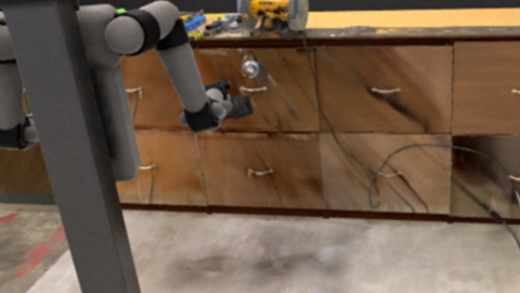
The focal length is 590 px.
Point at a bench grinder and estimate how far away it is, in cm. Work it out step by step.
Pixel: (295, 14)
Endpoints: (237, 7), (308, 7)
Size in the image = 308 - 237 = 71 px
Actual size ≈ 27.1 cm
Distance from the camera = focal length × actual size / size in the image = 590 × 27.1 / 71 = 225.2 cm
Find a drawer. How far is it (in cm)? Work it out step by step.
Pixel: (228, 177)
Endpoints: (201, 168), (321, 170)
Size in the image = √((321 - 201)² + (170 - 168)²) = 120 px
Actual size ≈ 53.1 cm
Distance from the camera = focal length × actual size / size in the image = 590 × 53.1 / 120 = 261.1 cm
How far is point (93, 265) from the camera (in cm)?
133.2
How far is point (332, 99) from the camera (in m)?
2.325
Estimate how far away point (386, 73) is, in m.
2.249
